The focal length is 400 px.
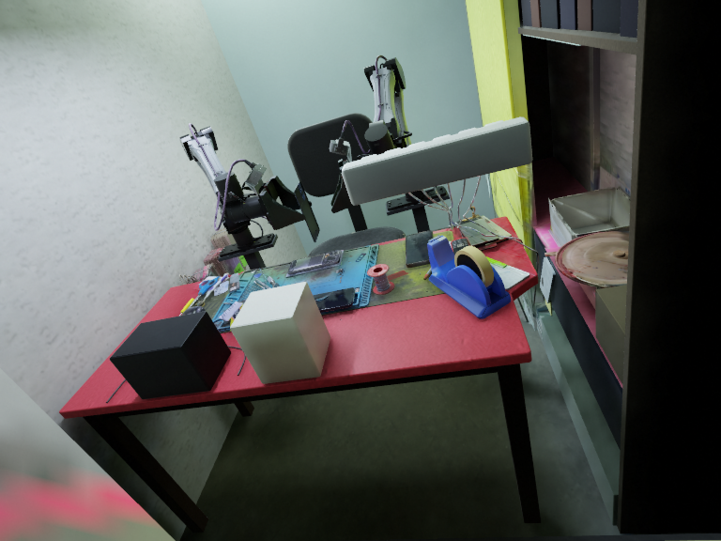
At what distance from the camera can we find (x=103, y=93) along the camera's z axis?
1284 mm

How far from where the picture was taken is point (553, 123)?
5.473ft

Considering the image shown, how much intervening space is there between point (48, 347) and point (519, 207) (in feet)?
4.51

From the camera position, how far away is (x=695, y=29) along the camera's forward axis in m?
0.42

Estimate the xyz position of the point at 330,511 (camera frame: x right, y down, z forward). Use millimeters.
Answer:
(-87, 706, 1181)

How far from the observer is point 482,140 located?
1.654ft

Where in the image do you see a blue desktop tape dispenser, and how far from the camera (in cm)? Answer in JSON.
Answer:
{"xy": [480, 295], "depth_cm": 79.9}

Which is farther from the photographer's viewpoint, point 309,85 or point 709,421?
point 309,85

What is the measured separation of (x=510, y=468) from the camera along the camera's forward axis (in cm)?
113.4

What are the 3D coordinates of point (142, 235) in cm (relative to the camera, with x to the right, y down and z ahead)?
(-71.9, -11.6, 132.8)

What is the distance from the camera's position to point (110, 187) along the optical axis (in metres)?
1.24

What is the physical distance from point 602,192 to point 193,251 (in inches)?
55.72

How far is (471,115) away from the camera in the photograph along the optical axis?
6.950 ft

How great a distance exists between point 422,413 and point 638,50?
1.19 metres

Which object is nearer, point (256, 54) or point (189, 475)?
point (189, 475)

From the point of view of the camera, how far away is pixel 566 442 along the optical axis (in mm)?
1148

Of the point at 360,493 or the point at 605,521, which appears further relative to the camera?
the point at 360,493

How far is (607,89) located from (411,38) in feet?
3.80
